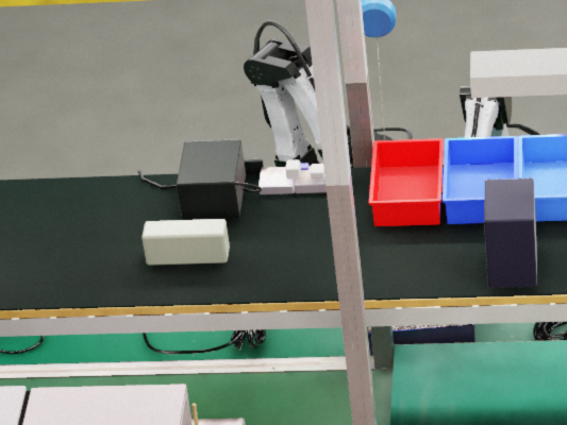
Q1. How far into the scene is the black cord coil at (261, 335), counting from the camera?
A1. ~486 centimetres

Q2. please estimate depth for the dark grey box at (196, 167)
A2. ~435 centimetres

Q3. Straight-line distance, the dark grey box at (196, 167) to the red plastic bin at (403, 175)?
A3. ~39 centimetres

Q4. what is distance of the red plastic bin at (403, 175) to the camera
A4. ~440 centimetres

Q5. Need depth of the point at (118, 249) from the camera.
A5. ~432 centimetres

